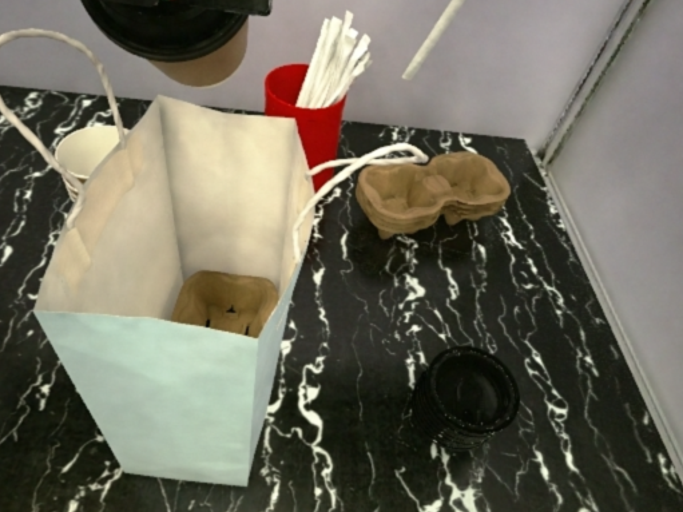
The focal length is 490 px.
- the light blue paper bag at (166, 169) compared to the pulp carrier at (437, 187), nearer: the light blue paper bag
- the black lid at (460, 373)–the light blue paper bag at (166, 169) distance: 34.8cm
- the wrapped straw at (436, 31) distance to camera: 38.1cm
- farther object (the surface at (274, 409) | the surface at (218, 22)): the surface at (274, 409)
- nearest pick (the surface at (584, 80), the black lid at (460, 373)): the black lid at (460, 373)
